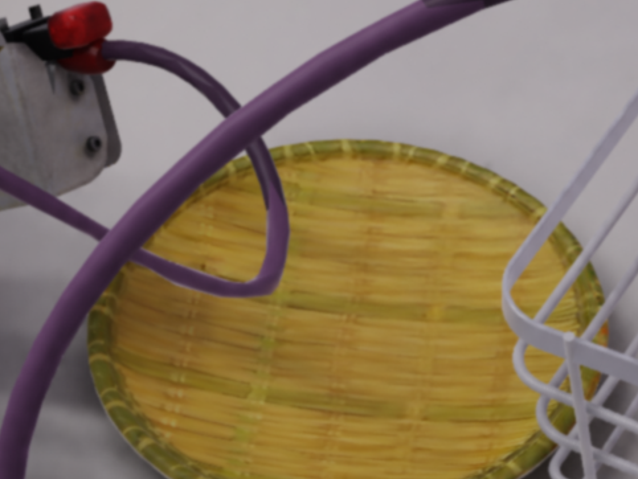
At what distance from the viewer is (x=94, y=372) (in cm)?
115.1

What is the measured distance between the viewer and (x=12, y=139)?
43.97 inches

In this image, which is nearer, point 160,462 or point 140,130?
point 160,462

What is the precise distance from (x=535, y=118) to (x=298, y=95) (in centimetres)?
63.7

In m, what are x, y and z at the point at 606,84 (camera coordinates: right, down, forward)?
(0.110, -0.059, 1.278)

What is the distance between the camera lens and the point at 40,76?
1.118 m

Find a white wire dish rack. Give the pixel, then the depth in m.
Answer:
[539,332], 1.035 m

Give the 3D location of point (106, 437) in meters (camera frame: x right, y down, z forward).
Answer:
(-0.074, 0.069, 1.162)

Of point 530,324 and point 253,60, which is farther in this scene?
point 253,60

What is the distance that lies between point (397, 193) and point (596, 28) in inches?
5.17

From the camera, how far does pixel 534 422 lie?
3.732 ft

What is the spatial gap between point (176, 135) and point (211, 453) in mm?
171

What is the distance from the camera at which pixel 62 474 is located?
3.777 ft

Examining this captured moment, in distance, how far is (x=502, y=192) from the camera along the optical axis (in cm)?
120.7

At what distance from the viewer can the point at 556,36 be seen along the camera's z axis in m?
1.297

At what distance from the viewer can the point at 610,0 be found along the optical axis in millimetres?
1310

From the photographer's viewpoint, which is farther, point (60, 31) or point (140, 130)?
point (140, 130)

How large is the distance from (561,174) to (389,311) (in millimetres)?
100
